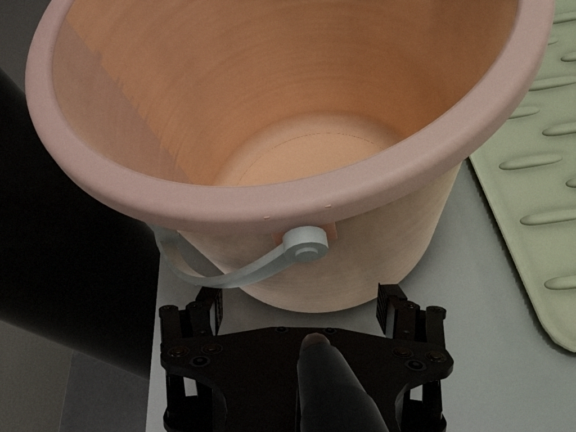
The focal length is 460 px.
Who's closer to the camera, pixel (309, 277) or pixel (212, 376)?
Pixel (212, 376).

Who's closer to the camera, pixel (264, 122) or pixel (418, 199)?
Pixel (418, 199).

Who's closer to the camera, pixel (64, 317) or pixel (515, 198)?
Pixel (515, 198).

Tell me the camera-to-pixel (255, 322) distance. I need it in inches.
10.8 inches.

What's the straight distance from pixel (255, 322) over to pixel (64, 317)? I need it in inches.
6.1 inches.

